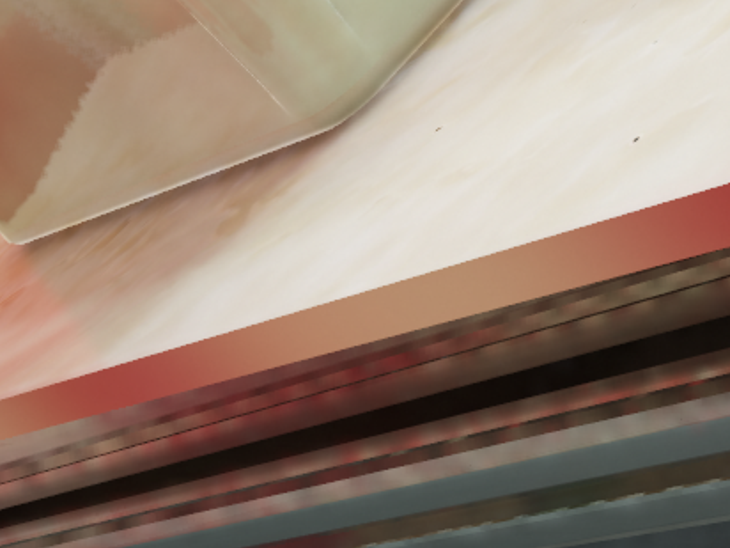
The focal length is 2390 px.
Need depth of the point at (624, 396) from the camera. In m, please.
0.612m
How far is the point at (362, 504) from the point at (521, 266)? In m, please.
0.116m
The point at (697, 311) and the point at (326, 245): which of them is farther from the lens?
the point at (326, 245)
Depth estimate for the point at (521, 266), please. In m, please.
0.600m
